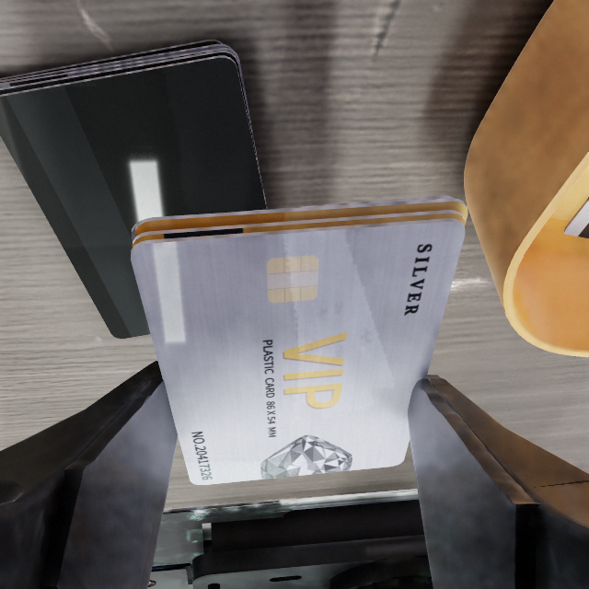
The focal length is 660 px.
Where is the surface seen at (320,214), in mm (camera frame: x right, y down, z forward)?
(4, -13, 106)

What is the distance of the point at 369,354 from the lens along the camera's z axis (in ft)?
0.431

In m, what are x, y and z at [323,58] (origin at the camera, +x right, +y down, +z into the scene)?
(0.007, -0.053, 0.149)

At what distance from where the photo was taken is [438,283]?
11.7cm

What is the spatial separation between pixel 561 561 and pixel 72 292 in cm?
15.9

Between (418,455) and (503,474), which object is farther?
(418,455)

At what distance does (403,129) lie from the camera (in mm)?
166

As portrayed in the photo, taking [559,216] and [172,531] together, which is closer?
[559,216]

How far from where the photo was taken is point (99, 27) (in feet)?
0.452

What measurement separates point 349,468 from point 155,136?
9.4cm

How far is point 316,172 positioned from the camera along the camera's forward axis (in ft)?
0.568

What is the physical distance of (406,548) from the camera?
12.75 inches

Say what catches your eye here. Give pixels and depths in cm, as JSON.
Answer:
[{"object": "black credit card", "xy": [209, 41], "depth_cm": 14.1}, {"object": "silver credit card", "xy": [338, 316], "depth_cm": 12.1}, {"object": "gold credit card", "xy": [312, 213], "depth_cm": 10.5}]

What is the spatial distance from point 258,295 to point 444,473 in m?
0.045

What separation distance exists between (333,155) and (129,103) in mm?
53

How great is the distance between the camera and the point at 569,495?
0.267 ft

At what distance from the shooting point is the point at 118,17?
5.38 inches

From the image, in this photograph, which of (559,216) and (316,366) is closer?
(316,366)
